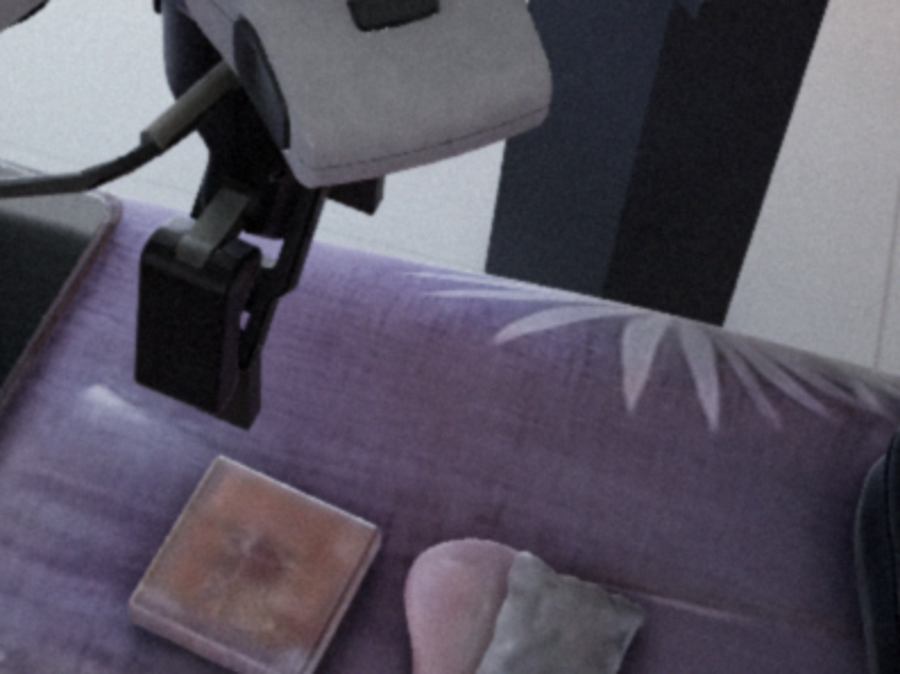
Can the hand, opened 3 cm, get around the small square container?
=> No.
